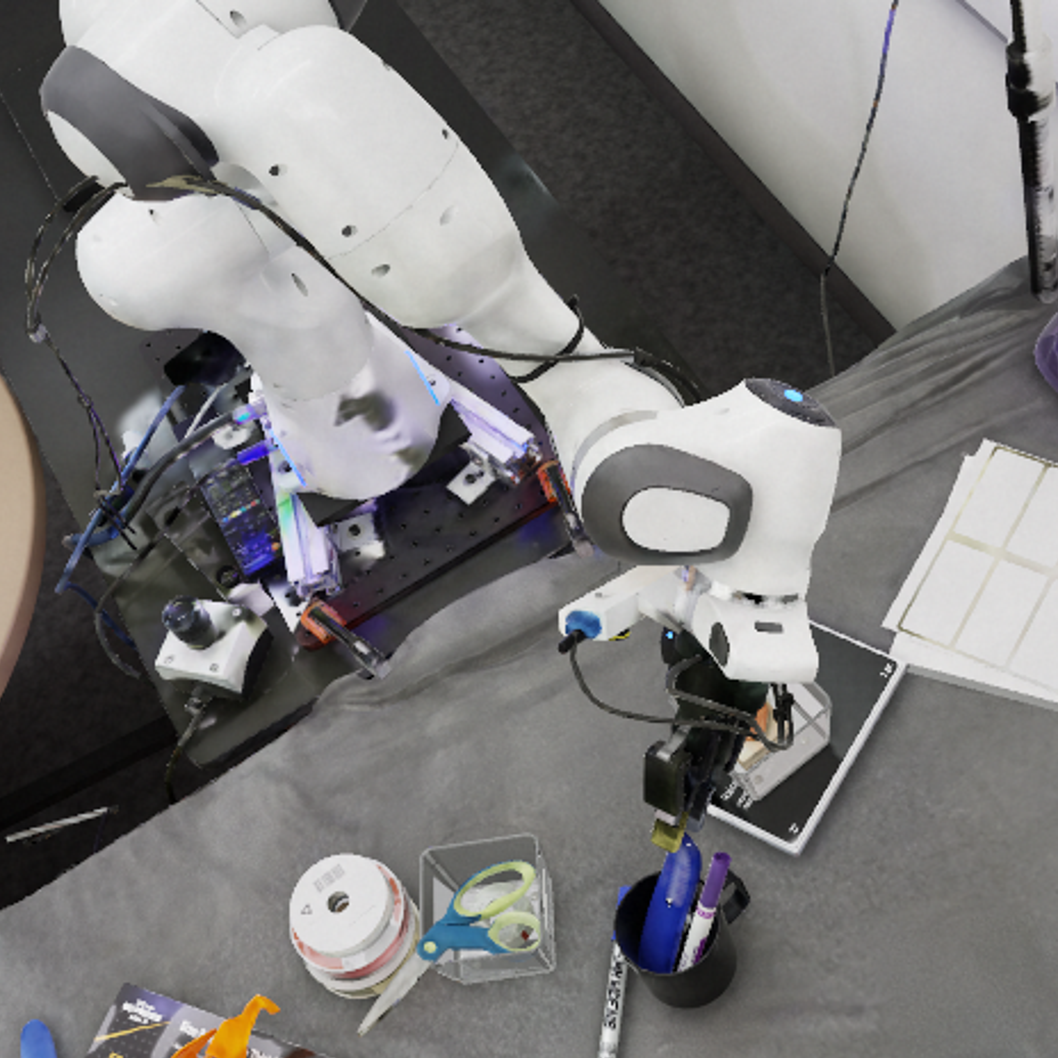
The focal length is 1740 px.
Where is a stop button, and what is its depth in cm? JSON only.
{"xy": [197, 646], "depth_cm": 158.0}
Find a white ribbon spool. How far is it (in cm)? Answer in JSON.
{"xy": [318, 917], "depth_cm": 141.9}
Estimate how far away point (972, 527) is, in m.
1.563
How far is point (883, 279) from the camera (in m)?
2.410
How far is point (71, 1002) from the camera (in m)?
1.489
